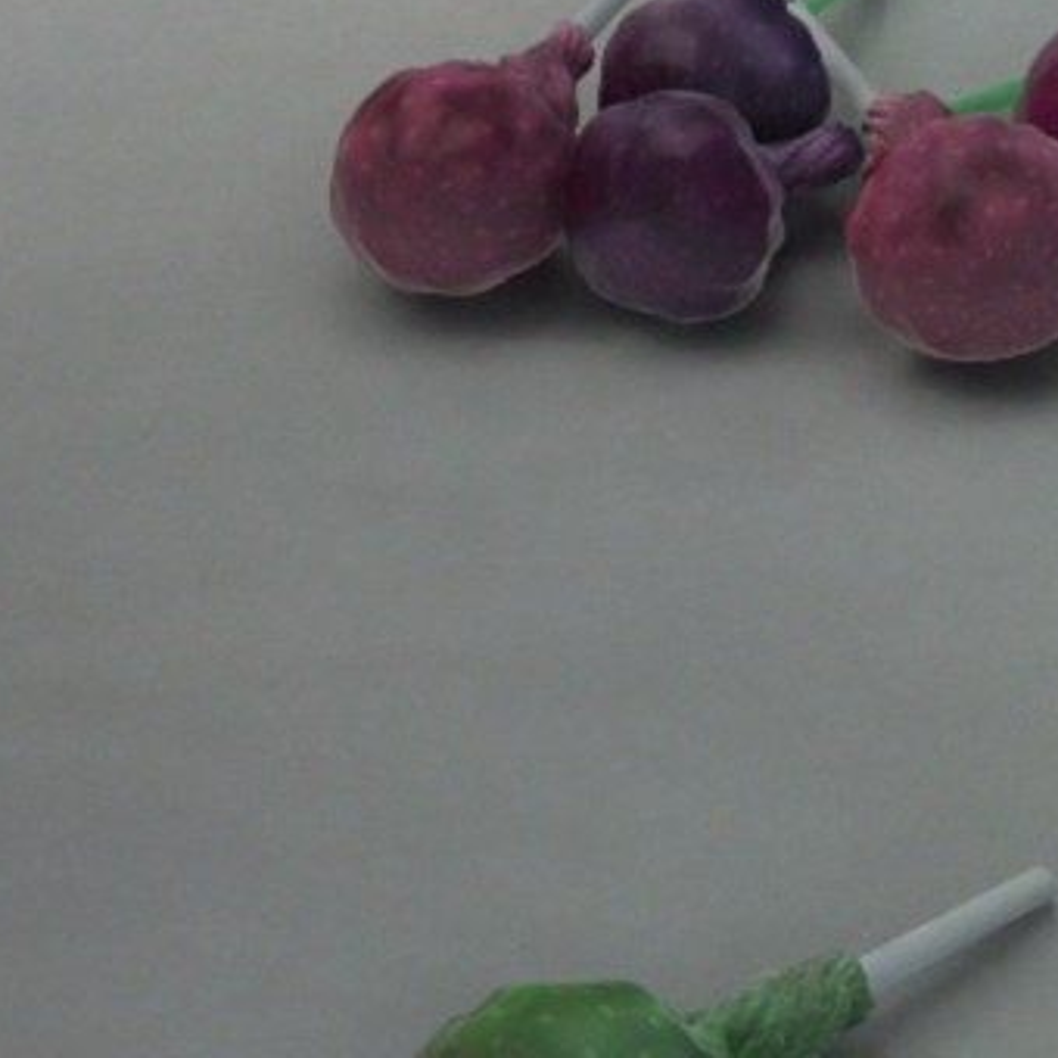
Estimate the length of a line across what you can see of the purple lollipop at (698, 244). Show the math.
Actual size ≈ 2.4 cm
Edge pixels: (682, 323), (729, 102)
Size in the image = sqrt((729 - 682)^2 + (323 - 102)^2) = 226 px
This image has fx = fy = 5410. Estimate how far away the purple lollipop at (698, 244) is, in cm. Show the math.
Depth = focal length * actual size / size in the image = 5410 * 2.4 / 226 = 57.5 cm
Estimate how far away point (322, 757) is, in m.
0.51
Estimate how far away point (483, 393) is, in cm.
57.2
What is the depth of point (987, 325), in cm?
55.4
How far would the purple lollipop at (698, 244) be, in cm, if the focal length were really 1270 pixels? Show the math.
Depth = focal length * actual size / size in the image = 1270 * 2.4 / 226 = 13.5 cm
